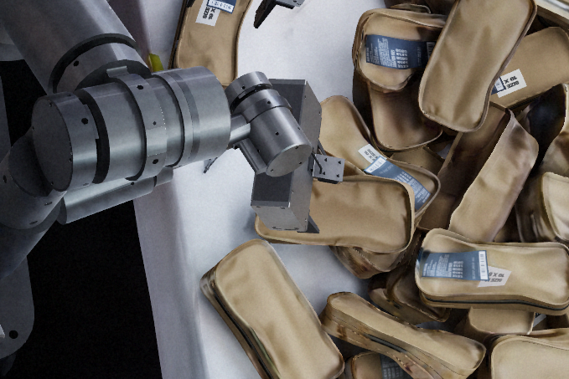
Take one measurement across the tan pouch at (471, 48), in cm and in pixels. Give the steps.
Physical size ≈ 9.3 cm
Edge pixels: (440, 33), (507, 66)
Size in the image = √((507 - 440)² + (66 - 33)²) = 75 px
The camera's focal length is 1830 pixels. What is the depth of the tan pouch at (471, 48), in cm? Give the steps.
Distance from the camera = focal length · physical size / size in the image = 1830 · 9.3 / 75 = 226.9 cm
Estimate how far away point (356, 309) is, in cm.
214.6
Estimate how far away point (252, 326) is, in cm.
212.1
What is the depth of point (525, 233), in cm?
220.1
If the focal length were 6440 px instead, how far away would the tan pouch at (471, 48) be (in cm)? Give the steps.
Distance from the camera = focal length · physical size / size in the image = 6440 · 9.3 / 75 = 798.6 cm
